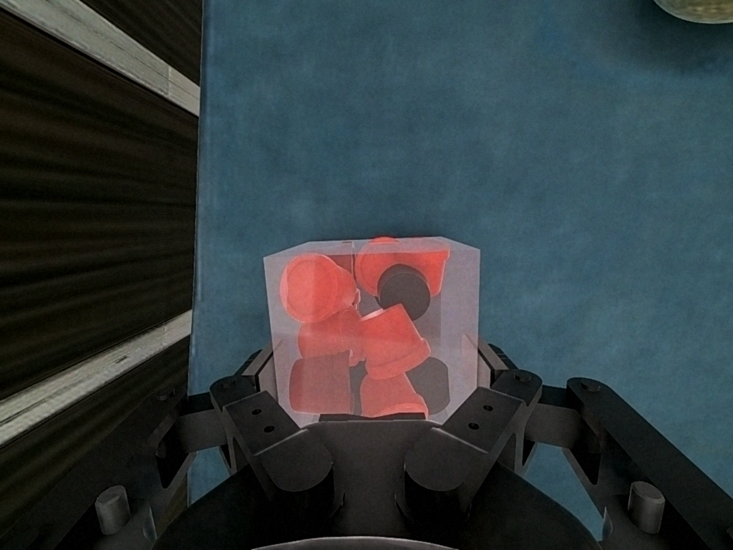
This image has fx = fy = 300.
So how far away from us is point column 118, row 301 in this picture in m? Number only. 0.537
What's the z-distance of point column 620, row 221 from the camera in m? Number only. 0.186
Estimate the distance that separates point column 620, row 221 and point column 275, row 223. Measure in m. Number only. 0.213
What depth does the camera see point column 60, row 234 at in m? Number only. 0.416
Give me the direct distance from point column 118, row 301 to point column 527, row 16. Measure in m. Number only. 0.670
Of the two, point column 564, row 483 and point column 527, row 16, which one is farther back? point column 564, row 483
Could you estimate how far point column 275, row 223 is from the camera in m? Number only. 0.196
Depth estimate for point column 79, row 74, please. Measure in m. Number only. 0.400
